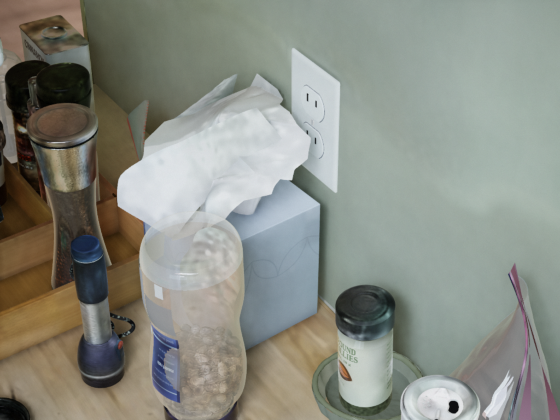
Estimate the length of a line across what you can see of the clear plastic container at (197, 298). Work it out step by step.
True span ≈ 7.3 cm
Edges: (148, 318), (240, 313)
Span in pixels = √((240 − 148)² + (318 − 313)²) = 92 px
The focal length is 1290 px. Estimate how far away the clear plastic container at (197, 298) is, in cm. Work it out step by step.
Distance = focal length × true span ÷ span in pixels = 1290 × 7.3 ÷ 92 = 102.4 cm
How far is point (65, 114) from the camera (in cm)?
114.8
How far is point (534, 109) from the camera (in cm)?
87.7
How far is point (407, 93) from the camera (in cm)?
99.9
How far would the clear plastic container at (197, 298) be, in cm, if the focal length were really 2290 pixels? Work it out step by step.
Distance = focal length × true span ÷ span in pixels = 2290 × 7.3 ÷ 92 = 181.7 cm
